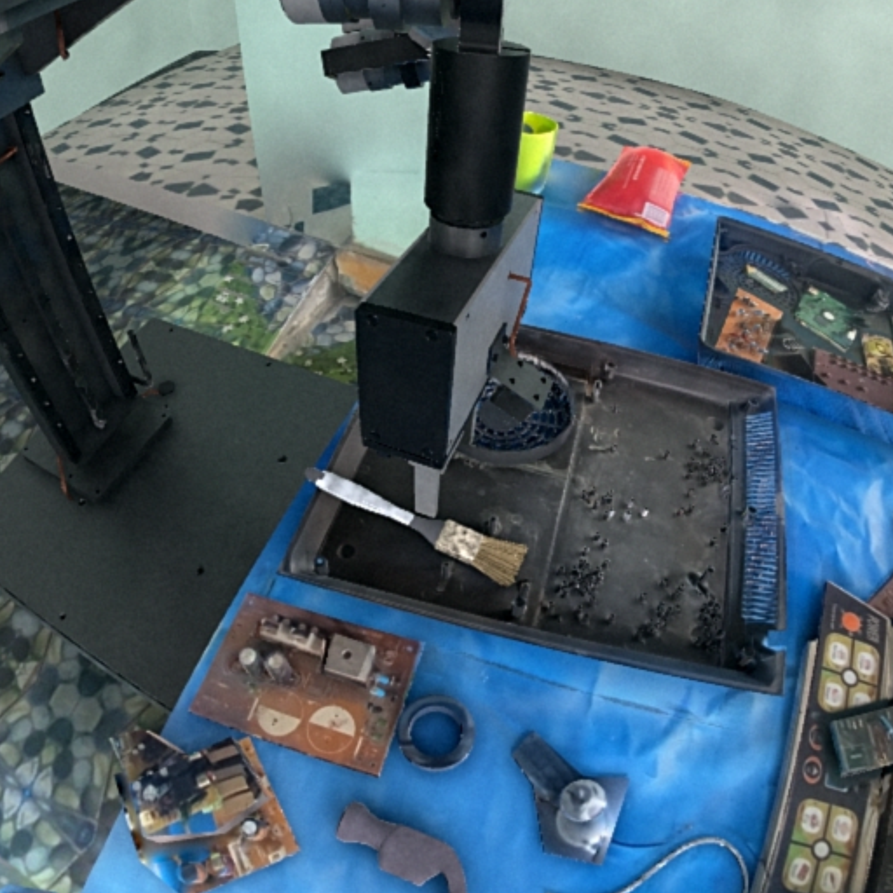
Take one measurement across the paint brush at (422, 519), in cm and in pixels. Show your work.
Physical span ≈ 16.0 cm
Edges: (324, 471), (519, 568)
Span in the image = √((519 − 324)² + (568 − 471)²) = 218 px
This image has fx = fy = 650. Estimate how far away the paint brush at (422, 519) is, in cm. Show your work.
Depth = focal length × physical span ÷ span in the image = 650 × 16.0 ÷ 218 = 47.7 cm
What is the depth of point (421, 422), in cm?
29.6
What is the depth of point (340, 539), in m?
0.479
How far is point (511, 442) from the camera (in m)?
0.550
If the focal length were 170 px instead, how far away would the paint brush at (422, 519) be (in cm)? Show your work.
Depth = focal length × physical span ÷ span in the image = 170 × 16.0 ÷ 218 = 12.5 cm
